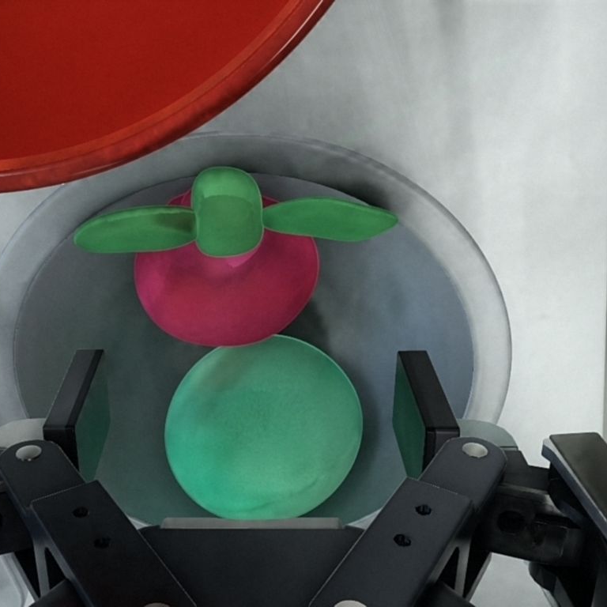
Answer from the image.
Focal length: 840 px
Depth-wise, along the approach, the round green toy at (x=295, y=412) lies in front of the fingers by 0.04 meters.
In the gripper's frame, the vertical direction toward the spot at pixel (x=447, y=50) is up.
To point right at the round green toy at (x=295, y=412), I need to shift 0.01 meters to the right and 0.04 meters down.
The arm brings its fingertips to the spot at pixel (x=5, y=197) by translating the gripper 0.07 meters to the left, 0.04 meters up and 0.03 meters forward.
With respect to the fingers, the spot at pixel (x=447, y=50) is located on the right.
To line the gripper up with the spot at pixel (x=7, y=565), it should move 0.08 meters to the left and 0.10 meters down.
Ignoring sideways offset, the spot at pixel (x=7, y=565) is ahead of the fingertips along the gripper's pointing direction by 0.04 meters.
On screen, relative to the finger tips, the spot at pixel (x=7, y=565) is lower.
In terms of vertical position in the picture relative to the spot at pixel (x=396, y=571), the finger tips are further up.
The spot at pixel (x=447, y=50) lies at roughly 0.21 meters from the camera.
